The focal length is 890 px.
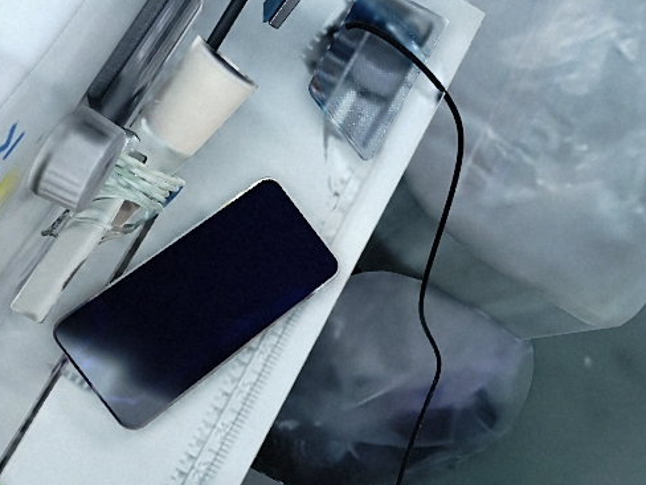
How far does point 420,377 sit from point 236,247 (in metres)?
0.649

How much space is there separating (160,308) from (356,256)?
0.404ft

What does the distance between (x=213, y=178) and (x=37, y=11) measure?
0.742 ft

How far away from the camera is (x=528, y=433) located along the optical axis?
4.454ft

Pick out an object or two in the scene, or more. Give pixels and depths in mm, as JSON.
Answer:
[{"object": "clear plastic box", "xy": [379, 81], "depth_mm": 576}, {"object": "beige cylinder", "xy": [185, 107], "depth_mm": 459}, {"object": "black phone", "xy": [227, 264], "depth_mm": 534}, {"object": "black pencil", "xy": [236, 3], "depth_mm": 463}]

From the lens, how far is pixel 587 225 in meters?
0.969

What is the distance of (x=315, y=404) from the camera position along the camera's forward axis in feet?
3.526

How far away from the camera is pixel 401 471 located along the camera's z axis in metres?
0.750

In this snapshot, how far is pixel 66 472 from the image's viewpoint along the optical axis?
510mm

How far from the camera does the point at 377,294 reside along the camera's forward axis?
1118 millimetres

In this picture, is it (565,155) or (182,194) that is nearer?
(182,194)

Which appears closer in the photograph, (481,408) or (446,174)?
(446,174)

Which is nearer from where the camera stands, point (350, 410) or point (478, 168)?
point (478, 168)

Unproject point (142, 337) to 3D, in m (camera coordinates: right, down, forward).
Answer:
(-0.102, 0.054, 0.518)

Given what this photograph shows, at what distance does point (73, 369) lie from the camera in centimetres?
51.9

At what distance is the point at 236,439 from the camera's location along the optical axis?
0.528 m

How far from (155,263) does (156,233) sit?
0.071 ft

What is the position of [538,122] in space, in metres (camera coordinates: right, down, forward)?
(0.234, -0.131, 0.948)
